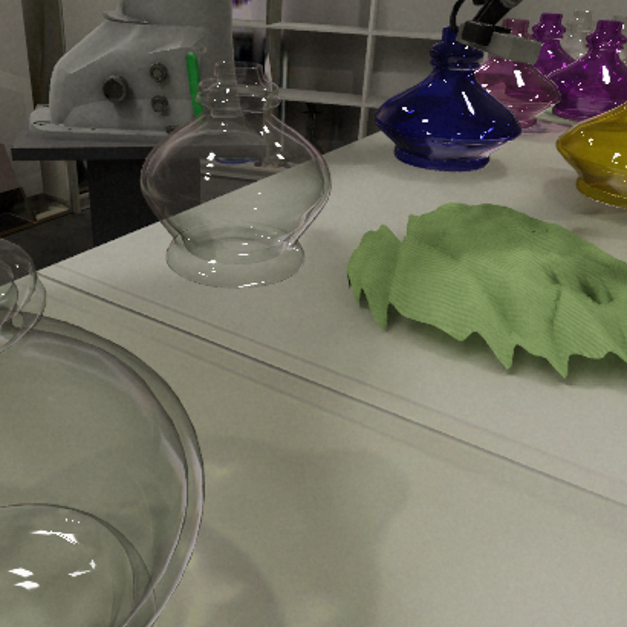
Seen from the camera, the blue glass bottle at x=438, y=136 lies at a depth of 23 inches.
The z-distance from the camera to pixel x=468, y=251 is 14 inches.
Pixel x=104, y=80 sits 23 inches from the camera.
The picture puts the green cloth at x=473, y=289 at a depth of 13 inches.
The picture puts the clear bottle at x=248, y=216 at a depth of 14 inches.
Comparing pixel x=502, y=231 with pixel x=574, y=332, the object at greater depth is pixel x=502, y=231.
